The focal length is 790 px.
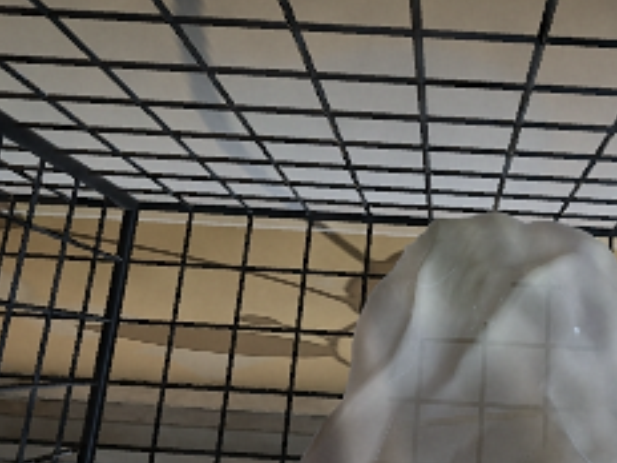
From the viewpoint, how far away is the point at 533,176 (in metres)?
0.095

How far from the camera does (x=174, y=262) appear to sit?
0.430 ft

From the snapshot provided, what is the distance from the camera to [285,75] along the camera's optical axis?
0.238ft

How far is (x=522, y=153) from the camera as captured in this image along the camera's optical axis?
0.283 feet

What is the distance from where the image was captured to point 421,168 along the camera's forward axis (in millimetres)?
98

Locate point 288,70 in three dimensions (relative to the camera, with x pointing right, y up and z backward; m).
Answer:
(-0.001, 0.015, -0.073)

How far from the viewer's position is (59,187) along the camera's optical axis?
0.127 m

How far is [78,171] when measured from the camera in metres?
0.114

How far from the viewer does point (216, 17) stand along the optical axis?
64 millimetres

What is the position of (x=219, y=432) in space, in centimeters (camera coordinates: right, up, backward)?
(-1.2, -3.0, -12.2)

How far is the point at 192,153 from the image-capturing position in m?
0.101

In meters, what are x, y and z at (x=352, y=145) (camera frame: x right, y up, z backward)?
(0.005, 0.010, -0.090)
